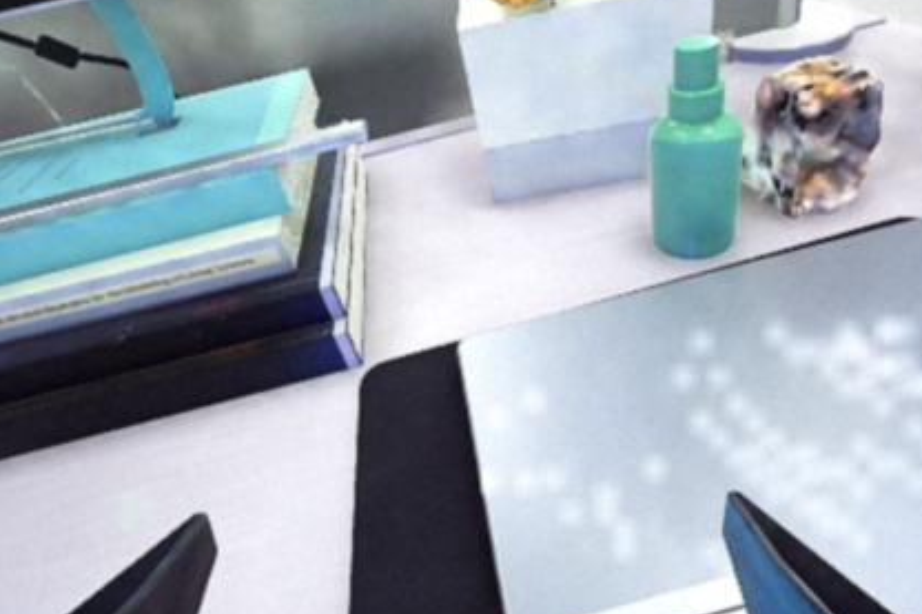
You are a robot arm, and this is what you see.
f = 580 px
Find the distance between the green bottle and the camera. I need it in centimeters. 29.6 cm
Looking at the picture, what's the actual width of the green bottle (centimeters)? 4.5 cm
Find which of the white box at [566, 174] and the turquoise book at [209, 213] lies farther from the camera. the white box
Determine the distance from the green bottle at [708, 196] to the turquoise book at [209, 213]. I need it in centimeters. 25.5 cm
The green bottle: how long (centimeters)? 11.5 cm
